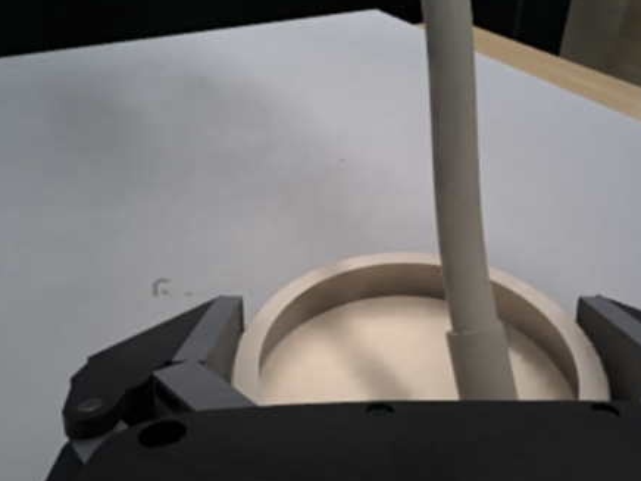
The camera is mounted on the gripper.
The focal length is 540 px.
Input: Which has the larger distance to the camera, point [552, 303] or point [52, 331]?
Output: point [52, 331]
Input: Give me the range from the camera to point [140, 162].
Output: approximately 30.8 cm
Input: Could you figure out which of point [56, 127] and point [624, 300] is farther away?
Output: point [56, 127]
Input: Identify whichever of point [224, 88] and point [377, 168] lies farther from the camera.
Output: point [224, 88]
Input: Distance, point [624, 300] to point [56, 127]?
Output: approximately 33.6 cm
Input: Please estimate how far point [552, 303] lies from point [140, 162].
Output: approximately 24.4 cm
